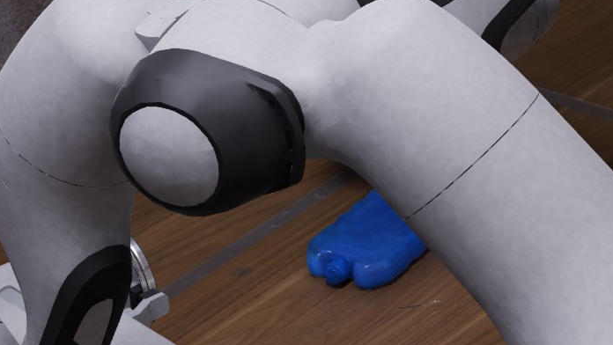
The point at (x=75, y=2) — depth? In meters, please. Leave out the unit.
1.73
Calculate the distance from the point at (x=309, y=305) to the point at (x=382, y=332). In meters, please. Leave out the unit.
0.08
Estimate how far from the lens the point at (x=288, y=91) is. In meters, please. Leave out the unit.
1.63
